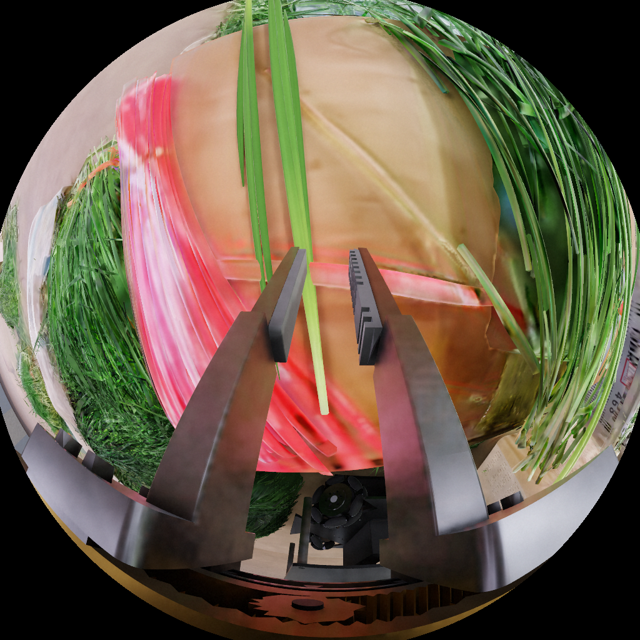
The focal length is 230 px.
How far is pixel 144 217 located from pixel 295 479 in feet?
2.38

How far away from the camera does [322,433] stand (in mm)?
157

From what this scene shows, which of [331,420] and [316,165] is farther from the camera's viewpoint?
[331,420]

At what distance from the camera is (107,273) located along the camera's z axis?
18.9 centimetres

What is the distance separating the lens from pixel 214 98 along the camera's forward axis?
3.38 inches

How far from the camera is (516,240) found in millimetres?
98

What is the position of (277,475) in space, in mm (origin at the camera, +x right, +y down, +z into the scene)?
(-114, 418, 510)

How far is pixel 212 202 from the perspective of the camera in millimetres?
110

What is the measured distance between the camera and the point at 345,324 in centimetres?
13.0

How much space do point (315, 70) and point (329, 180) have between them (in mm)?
84

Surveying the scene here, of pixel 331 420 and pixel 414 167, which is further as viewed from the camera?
pixel 331 420

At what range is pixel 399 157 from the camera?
98 millimetres

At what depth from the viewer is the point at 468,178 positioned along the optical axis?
0.10 m

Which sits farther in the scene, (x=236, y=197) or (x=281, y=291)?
(x=236, y=197)

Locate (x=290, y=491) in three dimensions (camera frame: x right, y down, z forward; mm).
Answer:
(-86, 507, 539)

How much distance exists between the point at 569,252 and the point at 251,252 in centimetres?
17.9

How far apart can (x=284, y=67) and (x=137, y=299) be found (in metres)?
0.18
